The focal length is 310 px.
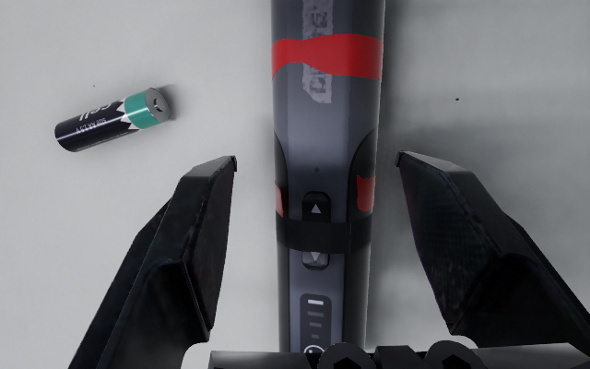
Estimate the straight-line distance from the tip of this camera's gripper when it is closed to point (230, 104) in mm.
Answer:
46

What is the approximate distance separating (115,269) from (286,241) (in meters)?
0.111

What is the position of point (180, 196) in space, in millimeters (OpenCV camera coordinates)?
(-25, 3, 68)

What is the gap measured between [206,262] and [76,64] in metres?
0.127

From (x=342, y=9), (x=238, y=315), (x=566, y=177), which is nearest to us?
(x=342, y=9)

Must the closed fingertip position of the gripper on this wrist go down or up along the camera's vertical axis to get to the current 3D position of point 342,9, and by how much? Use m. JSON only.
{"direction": "up", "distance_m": 0.036}

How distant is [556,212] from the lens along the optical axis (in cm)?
10.9

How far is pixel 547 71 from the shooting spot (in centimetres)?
10.1

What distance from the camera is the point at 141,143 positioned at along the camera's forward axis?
0.458 ft

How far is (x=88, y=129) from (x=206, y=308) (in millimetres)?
103

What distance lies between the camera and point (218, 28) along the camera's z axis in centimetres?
12.1

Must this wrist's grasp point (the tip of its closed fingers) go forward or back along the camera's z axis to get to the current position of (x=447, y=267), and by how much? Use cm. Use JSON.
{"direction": "back", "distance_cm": 3.2}

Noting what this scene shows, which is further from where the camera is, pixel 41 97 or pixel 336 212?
pixel 41 97

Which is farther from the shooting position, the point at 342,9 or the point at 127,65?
the point at 127,65

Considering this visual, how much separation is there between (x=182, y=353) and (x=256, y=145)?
0.080 metres

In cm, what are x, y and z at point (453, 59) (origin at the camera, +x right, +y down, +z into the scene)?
(5.4, -4.3, 10.6)

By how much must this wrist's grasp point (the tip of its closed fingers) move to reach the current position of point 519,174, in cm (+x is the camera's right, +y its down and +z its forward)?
(7.2, 0.5, 0.4)

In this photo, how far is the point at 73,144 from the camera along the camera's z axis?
133 millimetres

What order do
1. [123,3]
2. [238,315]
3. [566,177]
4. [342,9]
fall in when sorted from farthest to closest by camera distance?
[238,315]
[123,3]
[566,177]
[342,9]

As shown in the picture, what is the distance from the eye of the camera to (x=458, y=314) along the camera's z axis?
0.230 feet

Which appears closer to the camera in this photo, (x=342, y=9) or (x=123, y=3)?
(x=342, y=9)

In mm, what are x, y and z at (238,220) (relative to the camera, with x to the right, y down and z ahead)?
(-25, 16, 138)

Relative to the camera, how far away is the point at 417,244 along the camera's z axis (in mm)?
91

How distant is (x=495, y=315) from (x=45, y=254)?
0.671 feet

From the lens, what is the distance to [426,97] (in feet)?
0.362

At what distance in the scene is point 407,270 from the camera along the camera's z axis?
0.126 m

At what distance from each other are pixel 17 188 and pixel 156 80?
0.102 m
